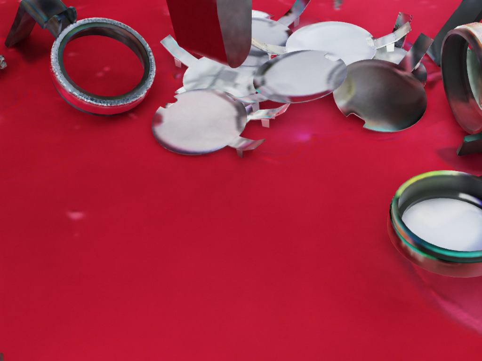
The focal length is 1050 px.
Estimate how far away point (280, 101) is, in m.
0.653
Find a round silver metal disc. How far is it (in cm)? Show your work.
Pixel: (201, 130)
Edges: (152, 119), (246, 124)
Size in the image = √((246 − 152)² + (124 − 119)²) = 94 px
Physical size ≈ 6.1 cm
Distance = focal length × physical size / size in the image = 1050 × 6.1 / 94 = 68.1 cm
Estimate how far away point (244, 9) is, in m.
0.517
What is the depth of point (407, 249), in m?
0.532
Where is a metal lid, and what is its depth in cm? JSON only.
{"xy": [403, 99], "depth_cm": 66.9}
